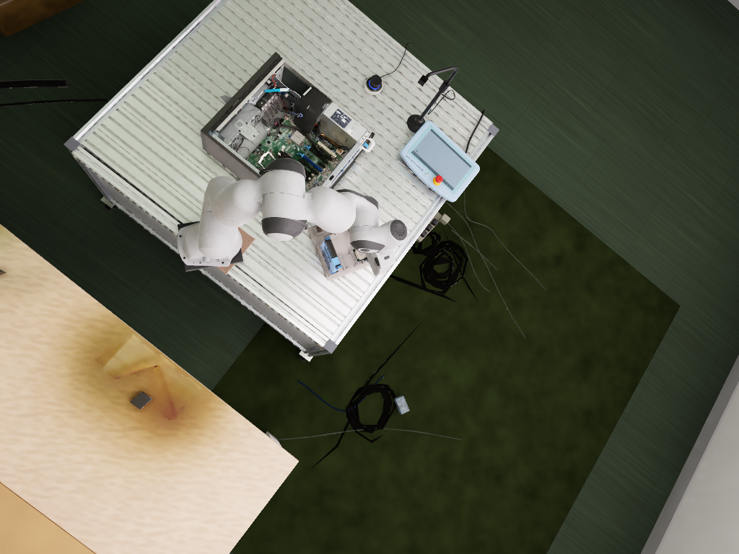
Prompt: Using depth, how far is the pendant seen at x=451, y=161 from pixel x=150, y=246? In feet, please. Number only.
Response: 4.9

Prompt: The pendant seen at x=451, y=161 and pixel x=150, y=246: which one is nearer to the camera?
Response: pendant seen at x=451, y=161

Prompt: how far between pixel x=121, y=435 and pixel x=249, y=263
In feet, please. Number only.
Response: 2.4

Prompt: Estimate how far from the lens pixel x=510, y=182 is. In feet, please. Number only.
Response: 10.6

